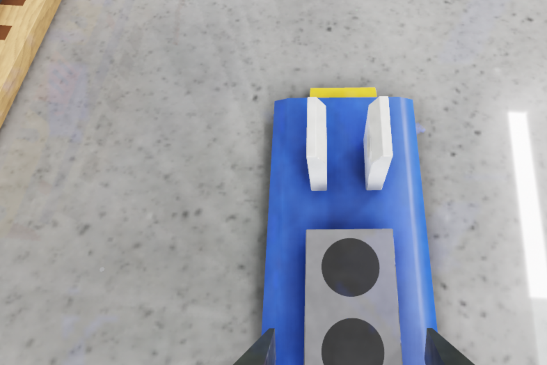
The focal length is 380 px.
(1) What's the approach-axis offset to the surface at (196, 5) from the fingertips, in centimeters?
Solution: I'd say 13.5 centimeters.
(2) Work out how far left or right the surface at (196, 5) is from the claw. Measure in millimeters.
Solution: About 76 millimeters left, I think.
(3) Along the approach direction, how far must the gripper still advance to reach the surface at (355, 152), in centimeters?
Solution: 6.1 centimeters along the approach axis.
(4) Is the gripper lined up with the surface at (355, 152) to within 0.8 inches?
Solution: nope
